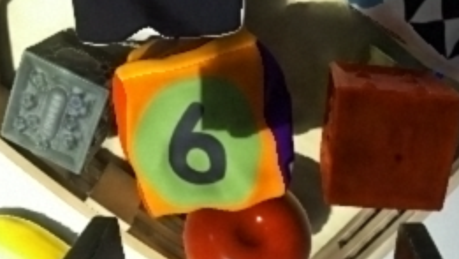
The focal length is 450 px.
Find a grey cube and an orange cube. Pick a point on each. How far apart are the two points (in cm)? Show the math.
Grey cube: pixel (76, 101), depth ≈ 22.0 cm
Orange cube: pixel (240, 110), depth ≈ 19.8 cm
Offset in the image plane ≈ 9.0 cm
Depth offset = 22.0 − 19.8 = 2.2 cm
Total distance = √(offset in the image plane² + depth offset²) = √(9.0² + 2.2²) = 9.3 cm
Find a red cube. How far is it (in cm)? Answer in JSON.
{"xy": [405, 136], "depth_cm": 18.1}
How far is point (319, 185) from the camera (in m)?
0.304
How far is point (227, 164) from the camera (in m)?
0.207
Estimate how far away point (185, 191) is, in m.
0.210
